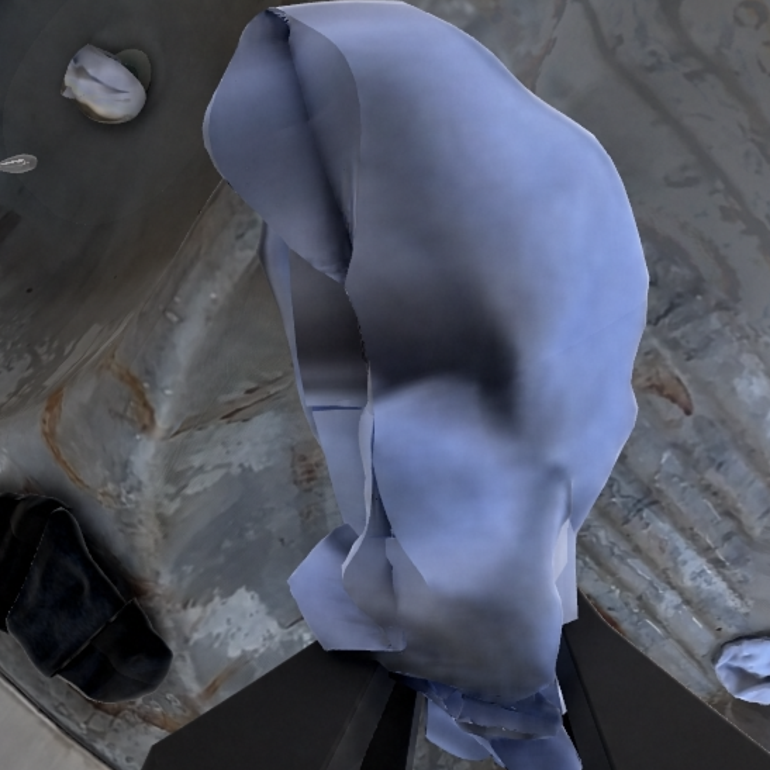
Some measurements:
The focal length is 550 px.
The along-axis distance from the fingertips to the black sock located at (44, 629) works out to 54 mm.
The lateral shift required before the jaws line up with the black sock located at (44, 629) is 248 mm to the left.
